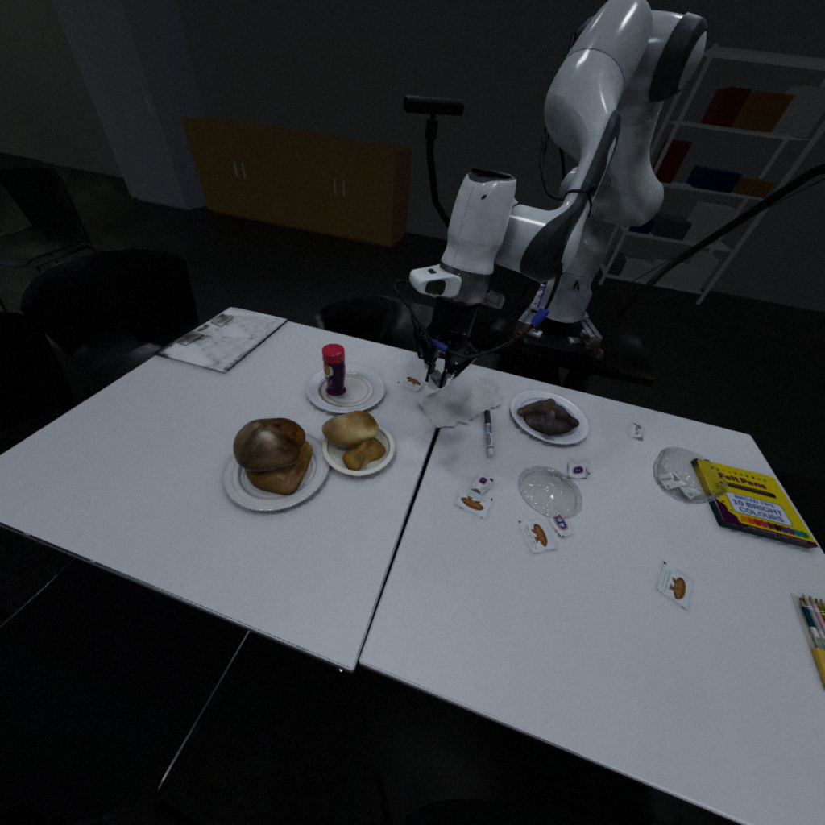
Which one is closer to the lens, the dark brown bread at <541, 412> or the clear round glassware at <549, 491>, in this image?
The clear round glassware is closest.
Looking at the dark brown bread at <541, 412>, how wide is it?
4.2 in or so.
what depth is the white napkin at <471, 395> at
34.1 in.
